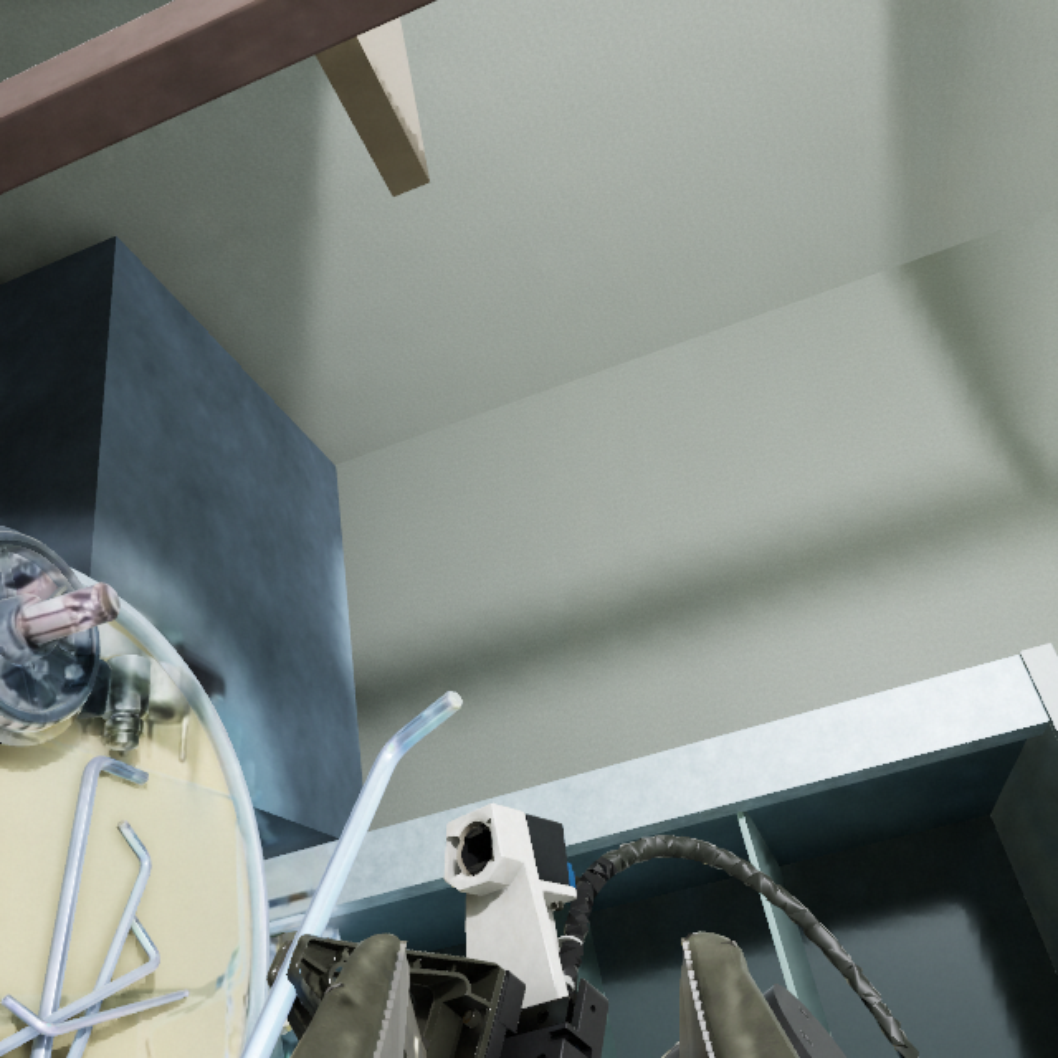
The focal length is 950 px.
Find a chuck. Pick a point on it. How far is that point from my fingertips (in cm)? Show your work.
Where the fingertips would meet: pixel (545, 976), depth ≈ 9.6 cm
Chuck: pixel (124, 714), depth ≈ 59.4 cm
Ahead = object depth − fingertip depth = 59.4 − 9.6 = 49.8 cm
Right of the fingertips ≈ -25.5 cm
Down from the fingertips ≈ 7.1 cm
Distance = √(ahead² + right² + down²) = √(49.8² + (-25.5)² + 7.1²) = 56.4 cm
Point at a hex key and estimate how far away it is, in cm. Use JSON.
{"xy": [316, 913], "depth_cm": 32.1}
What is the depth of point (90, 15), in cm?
106.1
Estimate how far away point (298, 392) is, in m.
1.643
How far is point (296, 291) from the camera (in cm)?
145.1
